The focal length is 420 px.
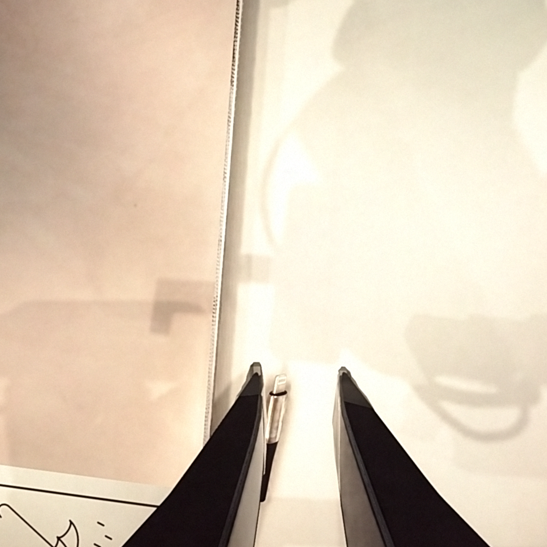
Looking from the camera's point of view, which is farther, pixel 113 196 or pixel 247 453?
pixel 113 196

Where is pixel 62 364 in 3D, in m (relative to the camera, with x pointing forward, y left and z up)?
(0.166, 0.081, -0.035)

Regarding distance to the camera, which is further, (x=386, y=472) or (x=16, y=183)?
(x=16, y=183)

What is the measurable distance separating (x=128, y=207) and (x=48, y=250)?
1.43 inches

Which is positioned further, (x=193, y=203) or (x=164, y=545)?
(x=193, y=203)

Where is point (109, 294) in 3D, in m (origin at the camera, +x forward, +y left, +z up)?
(0.165, 0.063, -0.008)

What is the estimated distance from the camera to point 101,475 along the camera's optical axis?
163 millimetres

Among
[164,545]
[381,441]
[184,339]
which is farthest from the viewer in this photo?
[184,339]

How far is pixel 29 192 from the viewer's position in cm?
17.1

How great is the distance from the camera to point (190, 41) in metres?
0.164

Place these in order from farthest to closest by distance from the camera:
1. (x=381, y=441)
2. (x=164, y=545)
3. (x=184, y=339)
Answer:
(x=184, y=339) → (x=381, y=441) → (x=164, y=545)

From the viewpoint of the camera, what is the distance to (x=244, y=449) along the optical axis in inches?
3.37

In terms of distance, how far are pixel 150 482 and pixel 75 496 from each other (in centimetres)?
3.0

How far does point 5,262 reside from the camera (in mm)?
171

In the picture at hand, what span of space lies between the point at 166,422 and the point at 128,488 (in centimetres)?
2.8

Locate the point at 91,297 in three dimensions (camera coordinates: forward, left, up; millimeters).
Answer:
(166, 70, -9)

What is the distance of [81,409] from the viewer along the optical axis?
0.541 feet

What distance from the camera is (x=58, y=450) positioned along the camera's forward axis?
165 millimetres

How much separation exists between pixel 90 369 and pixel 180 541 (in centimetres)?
11.3

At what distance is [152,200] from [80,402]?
8.2 centimetres

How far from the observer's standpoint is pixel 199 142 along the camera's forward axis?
0.533ft

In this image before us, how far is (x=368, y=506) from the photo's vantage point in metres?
0.075

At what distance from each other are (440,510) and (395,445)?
16mm
